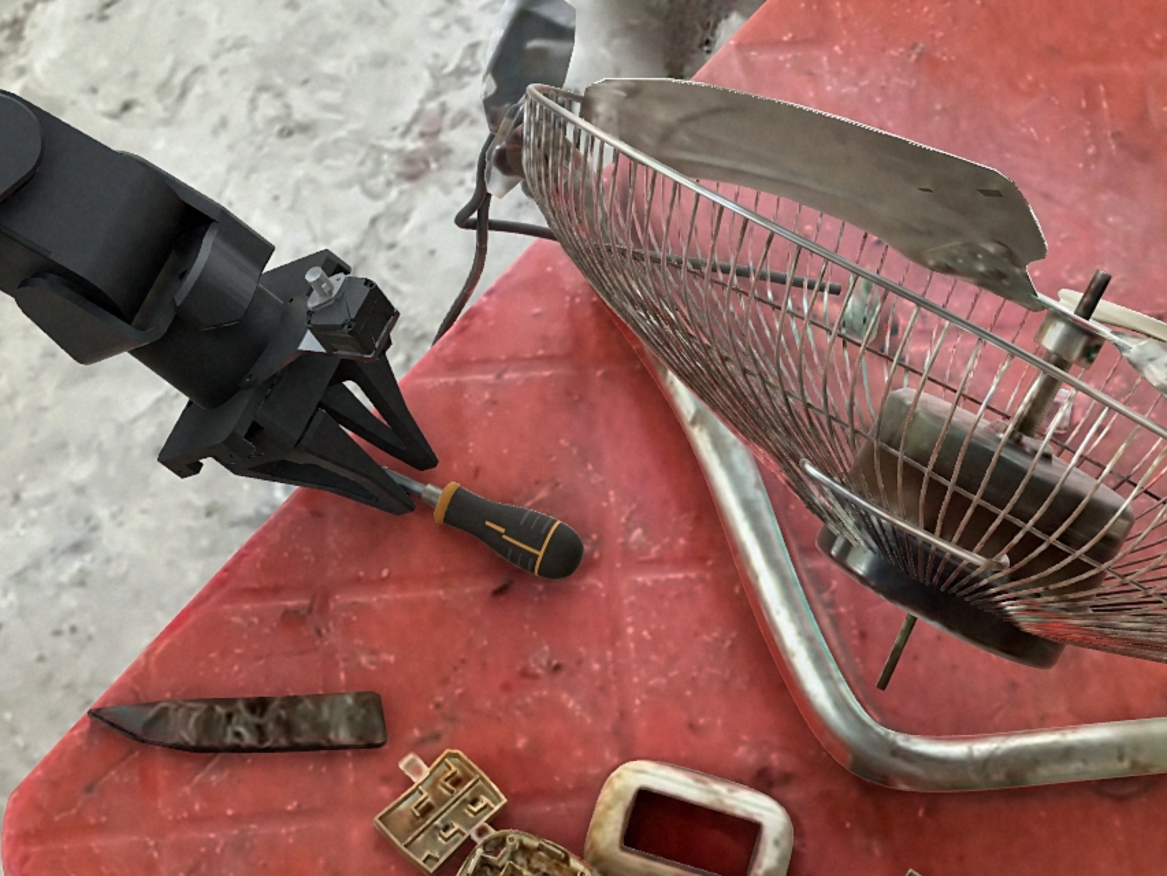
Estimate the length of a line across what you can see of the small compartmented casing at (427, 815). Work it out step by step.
Actual size ~ 5.0 cm
Opposite edges: (395, 848), (477, 766)
Apparent size = sqrt((477 - 395)**2 + (848 - 766)**2) = 116 px
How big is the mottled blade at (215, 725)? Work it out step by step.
Actual size ~ 11.4 cm
Opposite edges: (115, 730), (384, 719)
Apparent size = sqrt((384 - 115)**2 + (730 - 719)**2) = 269 px
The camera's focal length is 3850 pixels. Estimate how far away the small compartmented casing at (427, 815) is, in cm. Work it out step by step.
Distance = focal length * actual size / apparent size = 3850 * 5.0 / 116 = 165.9 cm
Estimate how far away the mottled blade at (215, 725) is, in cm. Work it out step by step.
Distance = focal length * actual size / apparent size = 3850 * 11.4 / 269 = 163.2 cm
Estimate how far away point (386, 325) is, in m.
1.57
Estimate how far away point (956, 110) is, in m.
1.78
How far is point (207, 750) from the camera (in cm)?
162.8
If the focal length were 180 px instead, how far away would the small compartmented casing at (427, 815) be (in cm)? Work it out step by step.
Distance = focal length * actual size / apparent size = 180 * 5.0 / 116 = 7.8 cm
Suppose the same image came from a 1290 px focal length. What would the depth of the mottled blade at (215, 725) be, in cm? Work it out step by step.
Distance = focal length * actual size / apparent size = 1290 * 11.4 / 269 = 54.7 cm
